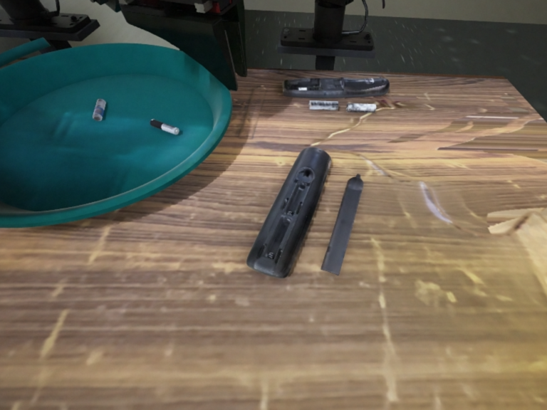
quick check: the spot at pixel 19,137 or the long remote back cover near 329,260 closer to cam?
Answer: long remote back cover near 329,260
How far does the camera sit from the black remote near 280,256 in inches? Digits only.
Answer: 9.4
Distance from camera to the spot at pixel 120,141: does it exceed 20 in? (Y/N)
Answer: N
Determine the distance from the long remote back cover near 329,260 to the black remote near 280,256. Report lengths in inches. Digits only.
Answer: 2.1
